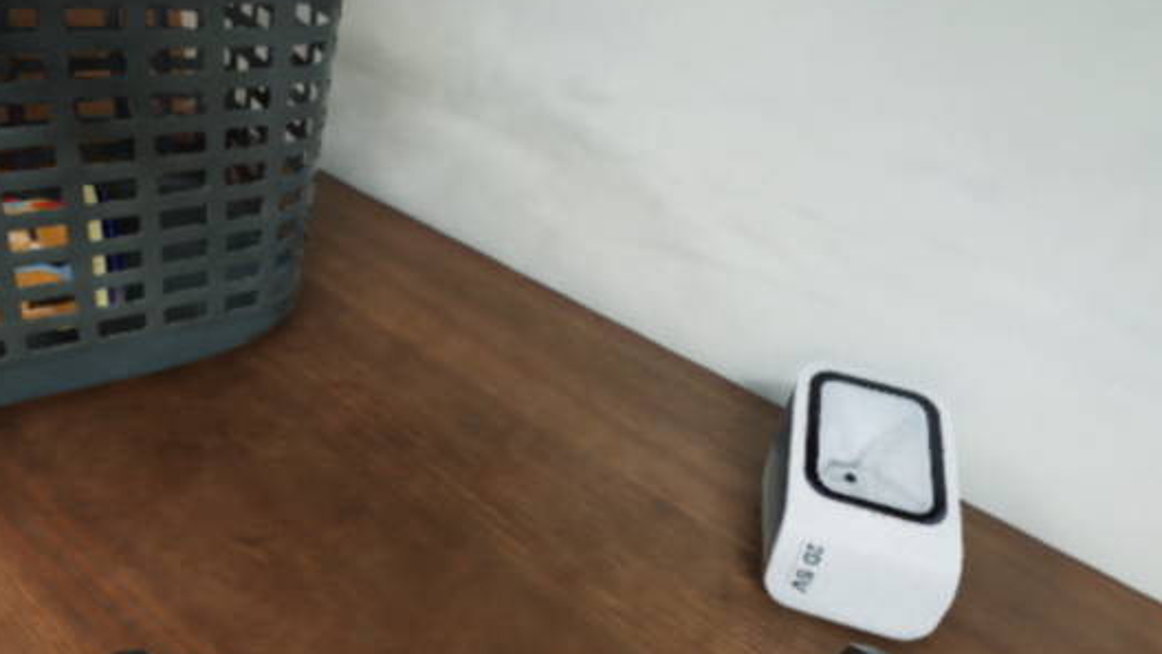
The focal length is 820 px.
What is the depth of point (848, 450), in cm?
48.1
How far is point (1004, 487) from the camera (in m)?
0.52
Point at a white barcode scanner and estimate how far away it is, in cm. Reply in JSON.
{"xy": [890, 456], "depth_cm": 46.9}
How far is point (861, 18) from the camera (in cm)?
47.9
